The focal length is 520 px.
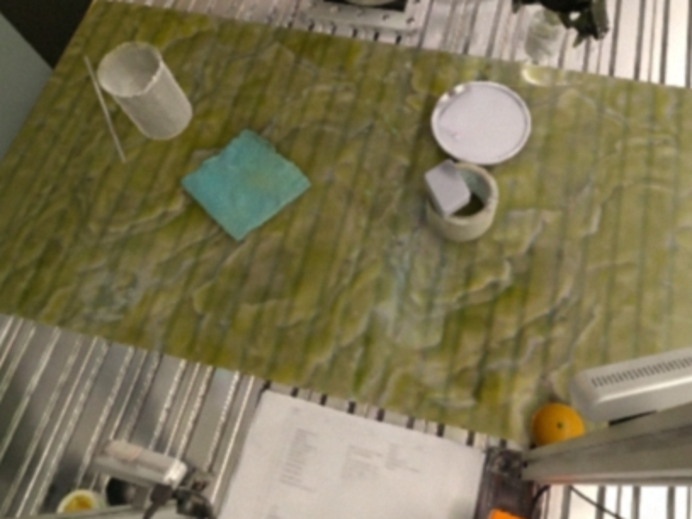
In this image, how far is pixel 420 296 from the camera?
2.401 ft

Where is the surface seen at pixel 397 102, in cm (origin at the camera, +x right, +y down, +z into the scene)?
(8.6, -25.8, 86.2)

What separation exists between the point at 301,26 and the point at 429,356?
0.632m

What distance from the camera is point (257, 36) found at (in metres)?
0.955

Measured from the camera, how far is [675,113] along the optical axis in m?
0.786

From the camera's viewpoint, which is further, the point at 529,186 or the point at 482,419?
the point at 529,186

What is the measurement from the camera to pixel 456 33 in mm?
903

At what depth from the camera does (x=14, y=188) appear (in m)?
0.897

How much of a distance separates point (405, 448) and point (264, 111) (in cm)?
57.8

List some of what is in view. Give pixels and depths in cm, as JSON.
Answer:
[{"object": "small grey box", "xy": [446, 203], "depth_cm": 69.3}, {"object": "translucent cup", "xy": [155, 84], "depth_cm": 79.7}, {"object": "blue cloth", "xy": [257, 193], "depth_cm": 82.4}, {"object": "white round plate", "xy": [480, 119], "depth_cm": 81.5}]

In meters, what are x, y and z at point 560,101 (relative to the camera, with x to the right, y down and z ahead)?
(0.347, -0.256, 0.822)

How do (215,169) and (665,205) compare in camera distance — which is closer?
(665,205)

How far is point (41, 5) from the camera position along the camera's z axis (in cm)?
114.1

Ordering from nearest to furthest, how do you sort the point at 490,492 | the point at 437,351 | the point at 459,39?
the point at 490,492
the point at 437,351
the point at 459,39

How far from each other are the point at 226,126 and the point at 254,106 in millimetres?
57

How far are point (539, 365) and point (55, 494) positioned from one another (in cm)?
64.8

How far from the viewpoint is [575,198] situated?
2.478ft

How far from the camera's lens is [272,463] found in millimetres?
673
